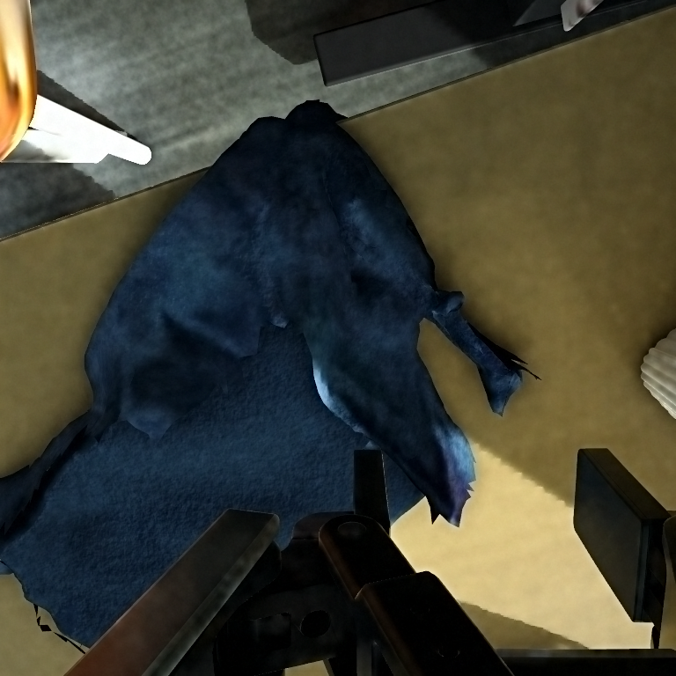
Relative to the camera, the spot at (281, 10) sits at a depth of 38.4 inches.
Looking through the camera, the spot at (568, 562) is about 13.1 inches away.
Of the spot at (582, 538) and the spot at (256, 525), the lower depth value goes to the spot at (256, 525).
From the lens, the spot at (456, 655) is about 3.3 inches away.
Measured in 3D, the distance from the spot at (568, 562) to the spot at (281, 10) is 35.0 inches.
Of the spot at (280, 407) and the spot at (517, 515), the shallower in depth is the spot at (280, 407).
The real-world distance between the spot at (280, 407) and the spot at (456, 655) is approximately 8.0 inches.
The Euclidean distance from the spot at (582, 538) to the spot at (256, 525) measures 3.4 inches.
